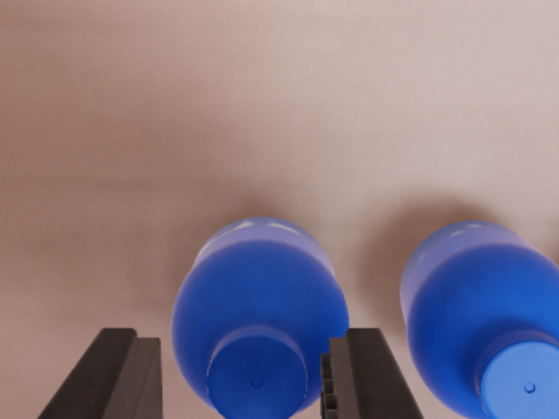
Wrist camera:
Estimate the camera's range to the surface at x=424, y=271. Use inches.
Roughly 5.9 in.

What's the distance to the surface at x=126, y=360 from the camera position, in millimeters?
Approximately 116 mm.

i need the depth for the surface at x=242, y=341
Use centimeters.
It's roughly 12.5 cm from the lens.

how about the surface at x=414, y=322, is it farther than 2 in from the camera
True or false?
True.

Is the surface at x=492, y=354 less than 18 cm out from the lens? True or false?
True.

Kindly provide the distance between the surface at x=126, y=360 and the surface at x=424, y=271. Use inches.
Estimated: 2.1 in.

